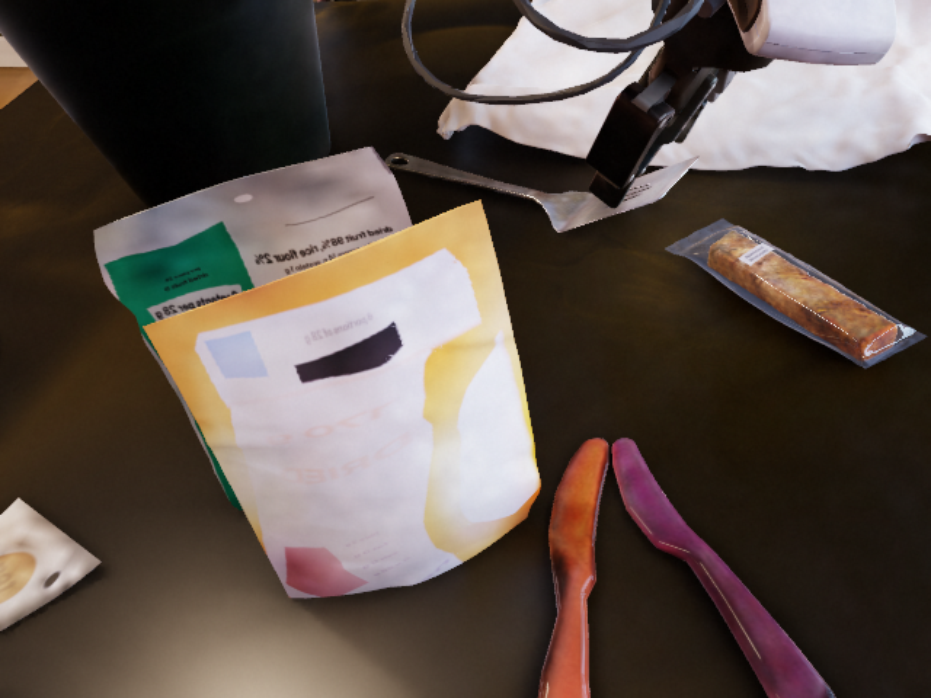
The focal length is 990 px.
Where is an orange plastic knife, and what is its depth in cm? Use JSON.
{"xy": [569, 659], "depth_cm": 43.8}
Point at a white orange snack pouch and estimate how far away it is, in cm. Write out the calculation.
Pixel: (309, 377)
Edges: (225, 475), (520, 363)
Apparent size = √((520 - 225)² + (475 - 363)²) = 316 px
Physical size ≈ 13.9 cm
Depth = focal length · physical size / apparent size = 990 · 13.9 / 316 = 43.5 cm
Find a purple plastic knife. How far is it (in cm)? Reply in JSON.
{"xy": [778, 674], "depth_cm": 41.5}
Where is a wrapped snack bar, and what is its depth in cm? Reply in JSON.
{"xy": [856, 329], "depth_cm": 53.2}
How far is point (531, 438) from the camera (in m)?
0.461
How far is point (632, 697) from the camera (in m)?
0.430
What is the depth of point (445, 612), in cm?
48.0
